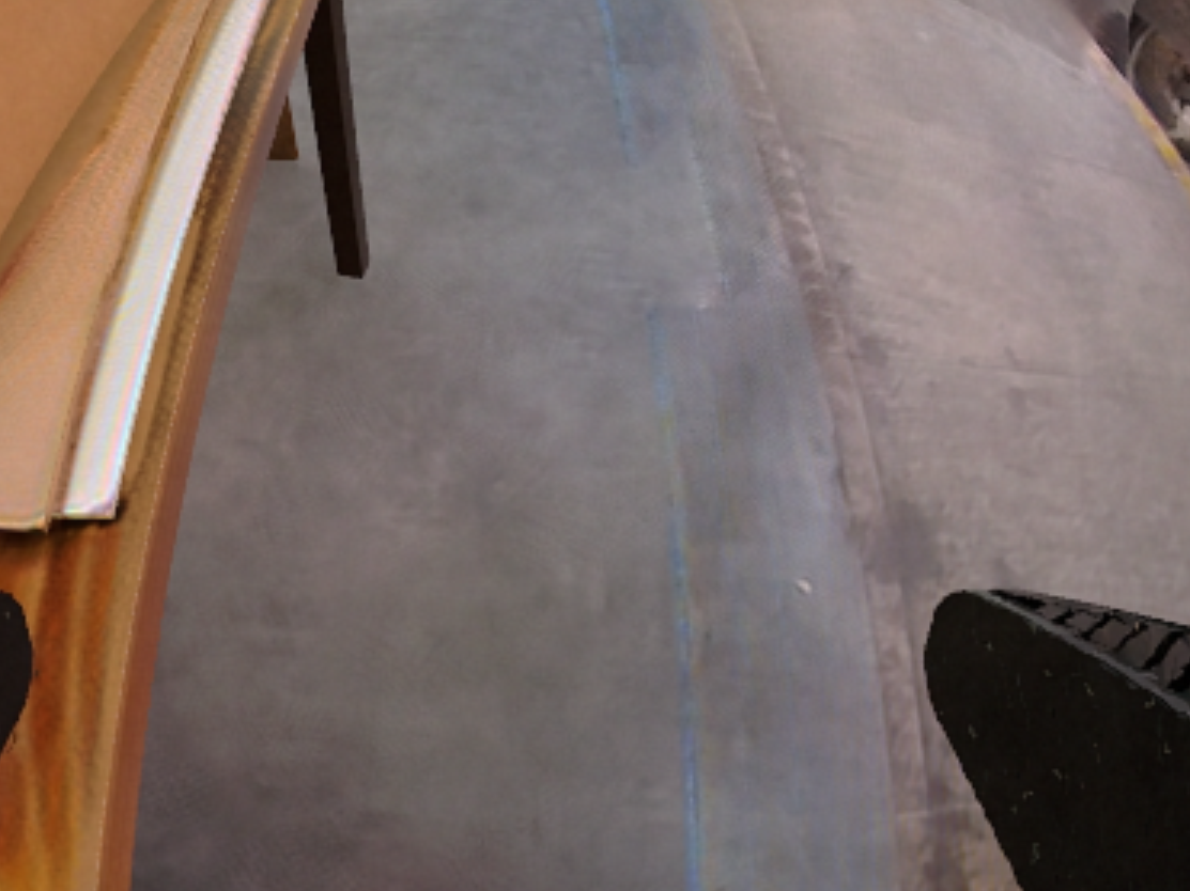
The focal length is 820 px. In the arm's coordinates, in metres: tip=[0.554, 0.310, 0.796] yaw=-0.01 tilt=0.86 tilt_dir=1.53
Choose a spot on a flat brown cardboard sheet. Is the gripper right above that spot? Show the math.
Flat brown cardboard sheet: at (8, 370)
Where the gripper would land: (461, 847)
Error right in the image ≈ -0.122 m
Error up in the image ≈ 0.085 m
Image right, in the arm's axes = (cos(yaw), sin(yaw)) = (cos(-0.01), sin(-0.01)) = (1.000, -0.010)
Image up, in the arm's axes = (-sin(yaw), cos(yaw)) = (0.010, 1.000)
Move = error right · image right + error up · image up = -0.122 · (1.000, -0.010) + 0.085 · (0.010, 1.000) = (-0.121, 0.086) m
Goal = tip + move = (0.554, 0.310) + (-0.121, 0.086) = (0.433, 0.396) m
Length of the move = √((-0.121)² + 0.086²) = 0.148 m
Lined up (within 0.02 m)? 0.148 ≥ 0.02, so no
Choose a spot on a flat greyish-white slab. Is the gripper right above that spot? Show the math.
Flat greyish-white slab: at (197, 129)
Where the gripper would land: (461, 847)
Error right in the image ≈ -0.091 m
Error up in the image ≈ 0.183 m
Image right, in the arm's axes = (cos(yaw), sin(yaw)) = (cos(-0.01), sin(-0.01)) = (1.000, -0.010)
Image up, in the arm's axes = (-sin(yaw), cos(yaw)) = (0.010, 1.000)
Move = error right · image right + error up · image up = -0.091 · (1.000, -0.010) + 0.183 · (0.010, 1.000) = (-0.089, 0.184) m
Goal = tip + move = (0.554, 0.310) + (-0.089, 0.184) = (0.465, 0.494) m
Length of the move = √((-0.089)² + 0.184²) = 0.204 m
Lined up (within 0.02 m)? 0.204 ≥ 0.02, so no
